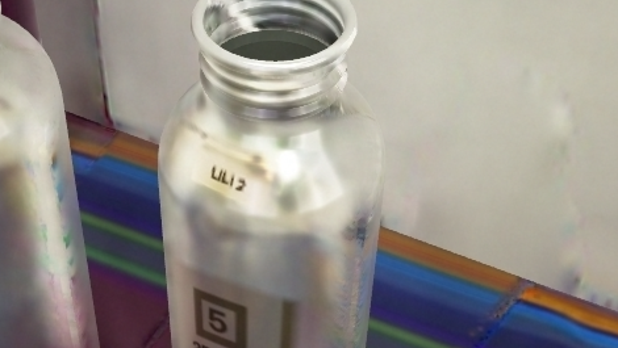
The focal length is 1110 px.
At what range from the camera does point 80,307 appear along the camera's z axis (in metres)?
0.307

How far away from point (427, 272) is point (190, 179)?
0.528 feet

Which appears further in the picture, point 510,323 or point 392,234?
point 392,234

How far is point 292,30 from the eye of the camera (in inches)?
9.84

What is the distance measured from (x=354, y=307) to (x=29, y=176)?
0.274ft

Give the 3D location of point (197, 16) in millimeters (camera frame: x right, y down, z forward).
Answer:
(-23, -32, 228)

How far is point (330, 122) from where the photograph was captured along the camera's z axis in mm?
237

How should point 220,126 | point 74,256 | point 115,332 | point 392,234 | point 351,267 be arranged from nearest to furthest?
point 220,126 < point 351,267 < point 74,256 < point 115,332 < point 392,234

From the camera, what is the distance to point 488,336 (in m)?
0.363

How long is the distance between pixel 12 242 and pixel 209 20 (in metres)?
0.077

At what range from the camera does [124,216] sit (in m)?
0.397

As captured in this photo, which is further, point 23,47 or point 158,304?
point 158,304

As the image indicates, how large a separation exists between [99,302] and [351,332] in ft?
0.402

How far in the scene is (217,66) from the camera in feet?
0.737

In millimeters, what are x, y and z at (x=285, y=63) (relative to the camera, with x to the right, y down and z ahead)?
(-5, -22, 218)

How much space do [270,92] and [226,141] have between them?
0.056 ft

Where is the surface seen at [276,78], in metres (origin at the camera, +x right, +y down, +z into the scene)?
(-0.006, -0.019, 0.221)

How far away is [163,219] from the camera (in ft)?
0.849

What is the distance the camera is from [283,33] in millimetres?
250

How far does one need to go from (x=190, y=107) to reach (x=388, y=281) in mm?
153

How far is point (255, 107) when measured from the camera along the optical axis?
8.96 inches

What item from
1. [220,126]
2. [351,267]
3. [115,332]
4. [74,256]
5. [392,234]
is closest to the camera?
[220,126]

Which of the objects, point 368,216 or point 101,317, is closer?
point 368,216
